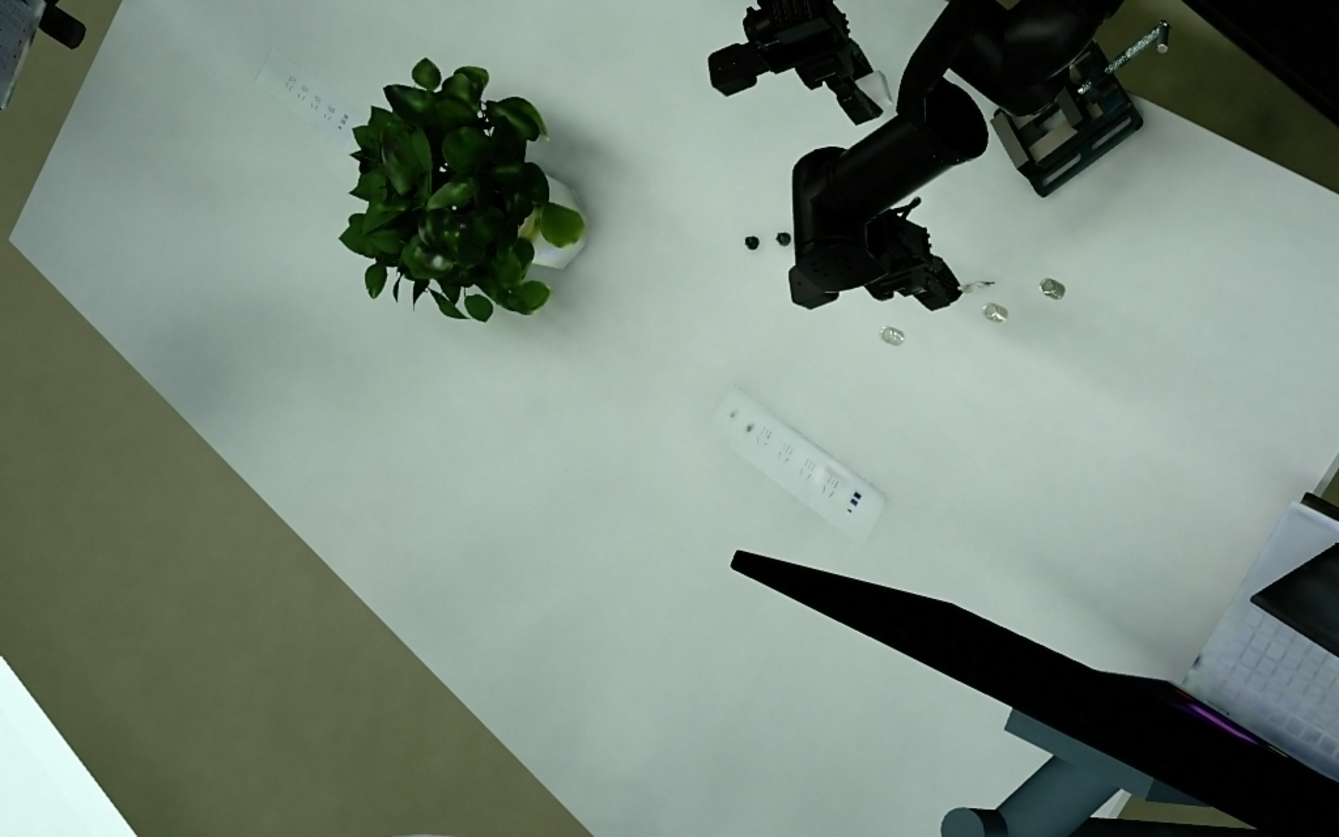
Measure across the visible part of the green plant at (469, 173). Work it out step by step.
Actual size ≈ 35.4 cm
Opposite edges: (450, 317), (484, 69)
Size in the image = √((484 − 450)² + (317 − 69)²) = 250 px
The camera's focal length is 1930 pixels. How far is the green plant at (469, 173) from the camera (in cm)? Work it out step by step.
Depth = focal length × actual size / size in the image = 1930 × 35.4 / 250 = 273.3 cm
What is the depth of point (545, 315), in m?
2.817
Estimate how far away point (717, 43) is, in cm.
270.7
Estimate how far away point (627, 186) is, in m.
2.764
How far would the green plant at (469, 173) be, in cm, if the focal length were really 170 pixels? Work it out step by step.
Depth = focal length × actual size / size in the image = 170 × 35.4 / 250 = 24.1 cm
